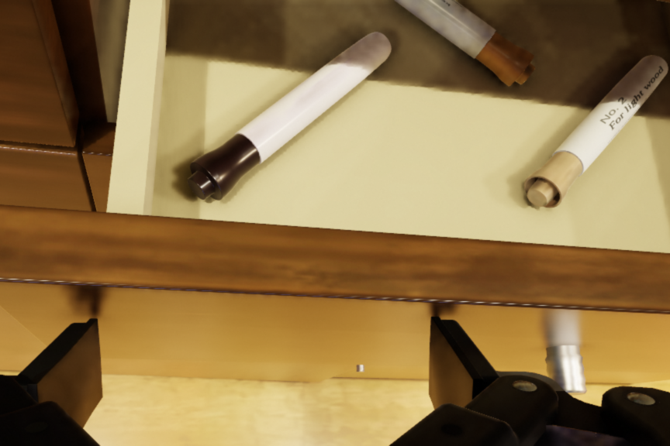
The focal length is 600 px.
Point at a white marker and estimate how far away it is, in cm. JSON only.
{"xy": [615, 119], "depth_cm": 29.4}
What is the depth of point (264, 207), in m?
0.257
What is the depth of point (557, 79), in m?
0.317
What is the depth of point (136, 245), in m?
0.128
